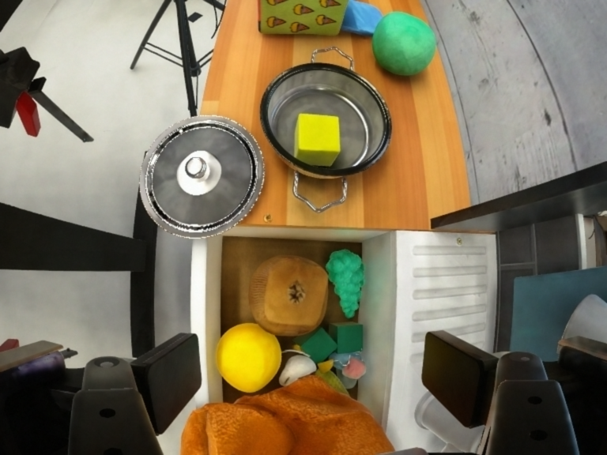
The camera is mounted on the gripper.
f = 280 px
The 3D distance between the surface at x=190, y=52 and the small steel pan near x=366, y=117 comes to 64.6 cm.
In camera coordinates, the steel pot lid near x=228, y=163 has a depth of 20.4 cm.
Depth-wise, of the green toy near x=344, y=278 and the yellow block near x=322, y=134, the nearer is the yellow block.
The depth gap between the green ball near x=404, y=47 and the farther black tripod stand near x=187, y=64 is 35.5 cm.
Along the camera's viewing axis, the surface at x=583, y=317 is 7.8 cm out.
The estimated depth of the brown rounded block near x=298, y=302 from the camera is 23.5 cm.
A string stretched from the green ball near x=404, y=47 to the brown rounded block near x=298, y=302 would measure 24.1 cm.
From the camera, the small steel pan near x=366, y=117 is more distant than the surface at x=516, y=157 by 5.4 cm.
